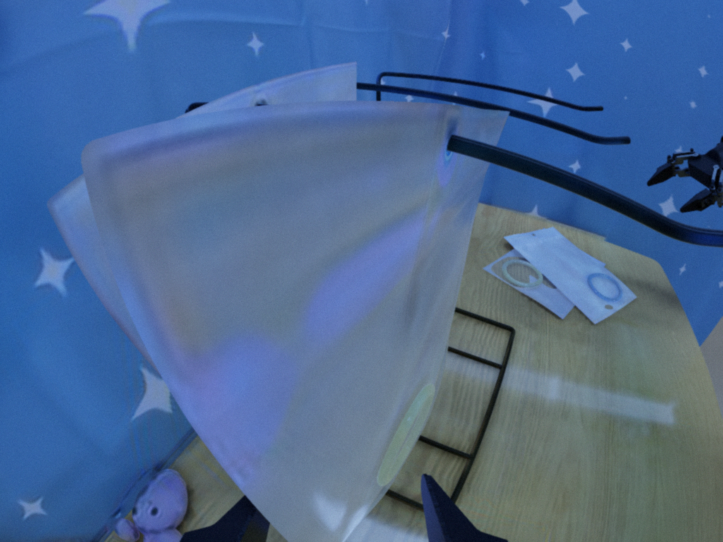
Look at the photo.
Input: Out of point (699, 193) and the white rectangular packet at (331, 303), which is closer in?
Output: white rectangular packet at (331, 303)
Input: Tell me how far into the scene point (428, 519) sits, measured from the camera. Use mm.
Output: 65
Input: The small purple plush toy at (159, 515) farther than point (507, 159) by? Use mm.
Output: 104
